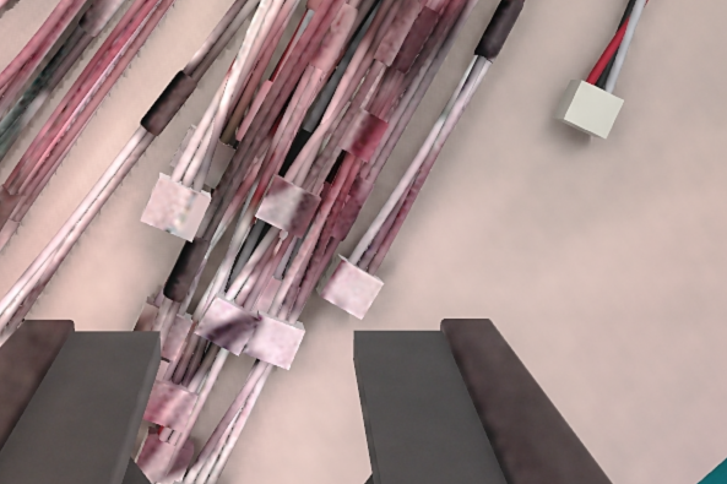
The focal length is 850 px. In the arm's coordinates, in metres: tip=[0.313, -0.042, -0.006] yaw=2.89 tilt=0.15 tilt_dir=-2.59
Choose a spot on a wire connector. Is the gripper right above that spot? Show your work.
Wire connector: at (169, 210)
Going straight down, the gripper lands at: (234, 296)
Error right in the picture ≈ -0.009 m
Error up in the picture ≈ 0.014 m
Picture right, in the arm's axes = (cos(yaw), sin(yaw)) = (cos(2.89), sin(2.89)) = (-0.969, 0.249)
Picture up, in the arm's axes = (-sin(yaw), cos(yaw)) = (-0.249, -0.969)
Move = error right × picture right + error up × picture up = -0.009 × (-0.969, 0.249) + 0.014 × (-0.249, -0.969) = (0.005, -0.016) m
New position = tip + move = (0.313, -0.042) + (0.005, -0.016) = (0.318, -0.058) m
Distance to move = √(0.005² + (-0.016)²) = 0.017 m
Lined up (within 0.02 m)? 0.017 < 0.02, so yes
